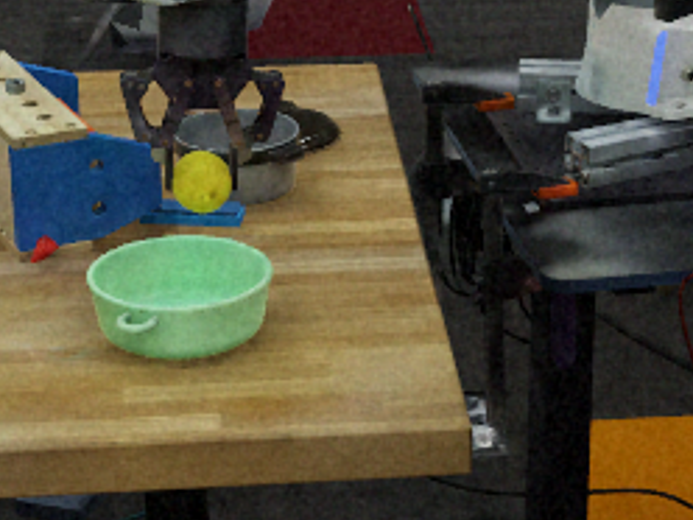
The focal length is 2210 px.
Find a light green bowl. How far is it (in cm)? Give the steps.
Position in the image: (219, 286)
Opposite edges: (92, 297), (268, 297)
Size in pixels = 268 - 92 = 176 px
Real size ~ 14.4 cm
Distance from the camera = focal length * real size / size in pixels = 2210 * 14.4 / 176 = 180.8 cm
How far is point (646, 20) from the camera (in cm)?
219.1
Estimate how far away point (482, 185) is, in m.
2.12
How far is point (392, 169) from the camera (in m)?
2.25
